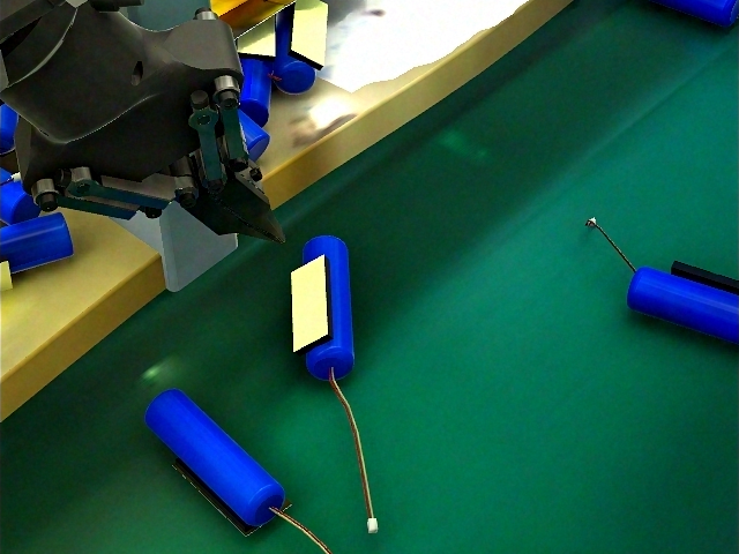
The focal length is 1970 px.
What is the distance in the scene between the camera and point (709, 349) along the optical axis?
2.667ft

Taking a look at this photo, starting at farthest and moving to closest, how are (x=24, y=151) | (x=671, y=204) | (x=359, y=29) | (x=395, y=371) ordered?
(x=359, y=29) > (x=671, y=204) > (x=395, y=371) > (x=24, y=151)

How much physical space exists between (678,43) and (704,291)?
184mm

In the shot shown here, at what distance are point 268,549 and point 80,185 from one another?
159 mm

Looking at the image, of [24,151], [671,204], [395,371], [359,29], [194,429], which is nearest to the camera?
[24,151]

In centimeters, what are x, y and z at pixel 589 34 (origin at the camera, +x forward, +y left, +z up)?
(95.5, -10.7, 11.8)

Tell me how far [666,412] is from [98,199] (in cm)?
24.5

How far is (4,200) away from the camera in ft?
2.722

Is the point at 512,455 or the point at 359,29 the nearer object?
the point at 512,455

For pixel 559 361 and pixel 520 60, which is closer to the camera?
pixel 559 361

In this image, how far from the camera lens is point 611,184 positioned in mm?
882

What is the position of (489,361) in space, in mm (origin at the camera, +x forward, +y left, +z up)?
(812, -49, -35)

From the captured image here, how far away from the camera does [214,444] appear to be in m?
0.755

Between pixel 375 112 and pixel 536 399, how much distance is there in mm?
170

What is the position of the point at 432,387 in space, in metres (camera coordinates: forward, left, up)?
(0.803, -0.026, -0.045)

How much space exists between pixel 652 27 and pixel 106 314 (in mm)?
315

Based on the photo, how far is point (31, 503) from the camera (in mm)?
767

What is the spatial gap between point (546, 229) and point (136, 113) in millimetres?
241

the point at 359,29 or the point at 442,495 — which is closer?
the point at 442,495

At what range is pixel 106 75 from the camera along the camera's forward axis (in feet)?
2.154

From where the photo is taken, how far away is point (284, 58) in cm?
88.6

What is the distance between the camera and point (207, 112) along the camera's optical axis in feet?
2.251

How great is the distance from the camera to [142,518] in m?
0.761
